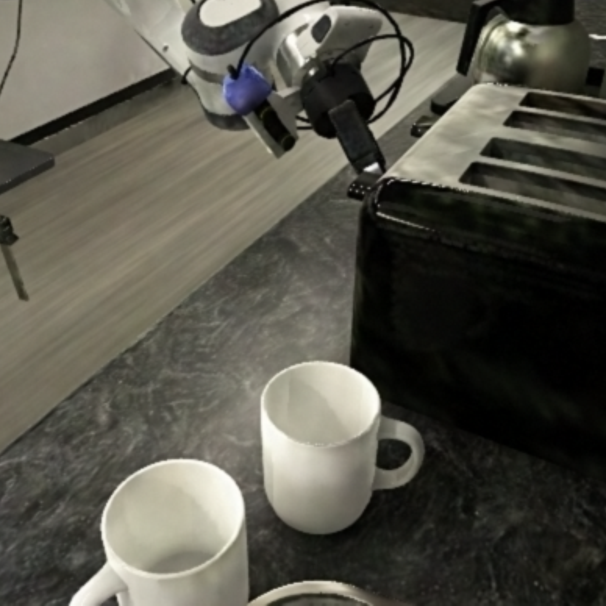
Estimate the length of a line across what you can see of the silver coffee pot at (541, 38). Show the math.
Physical size ≈ 18.1 cm
Opposite edges: (465, 29), (590, 36)
Size in the image = sqrt((590 - 465)^2 + (36 - 29)^2) = 125 px
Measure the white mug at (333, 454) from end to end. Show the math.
Physical size ≈ 10.4 cm
Opposite edges: (274, 376), (368, 501)
Size in the image = sqrt((368 - 274)^2 + (501 - 376)^2) = 156 px
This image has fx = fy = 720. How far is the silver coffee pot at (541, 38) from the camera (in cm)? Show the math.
Depth = focal length * physical size / size in the image = 720 * 18.1 / 125 = 104.3 cm
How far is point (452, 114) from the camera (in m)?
0.61
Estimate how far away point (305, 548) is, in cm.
47.5
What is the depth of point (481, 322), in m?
0.50
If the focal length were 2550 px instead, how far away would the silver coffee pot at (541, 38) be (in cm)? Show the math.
Depth = focal length * physical size / size in the image = 2550 * 18.1 / 125 = 369.2 cm
